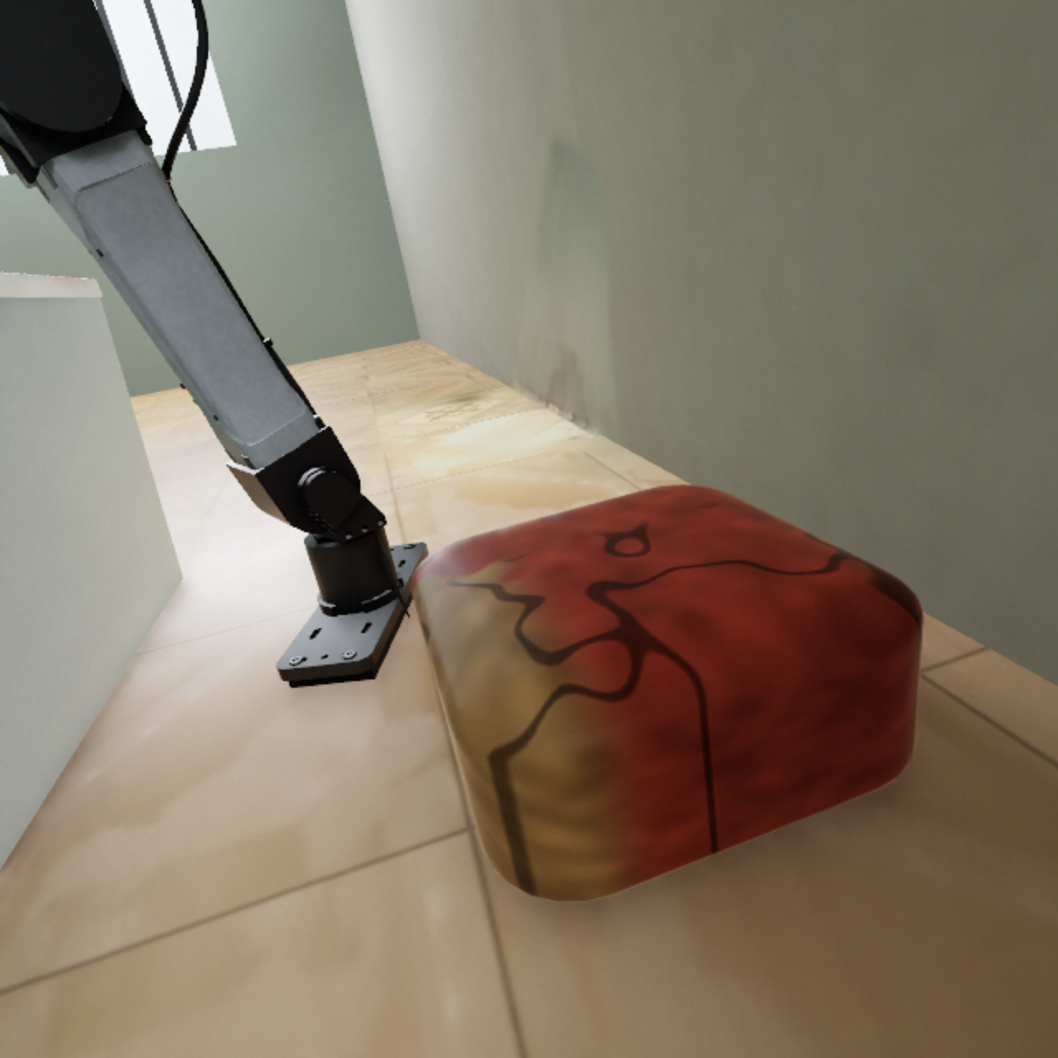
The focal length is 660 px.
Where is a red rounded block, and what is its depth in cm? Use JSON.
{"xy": [594, 766], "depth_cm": 23.6}
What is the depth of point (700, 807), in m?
0.258
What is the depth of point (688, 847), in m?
0.263
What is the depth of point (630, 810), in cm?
24.8
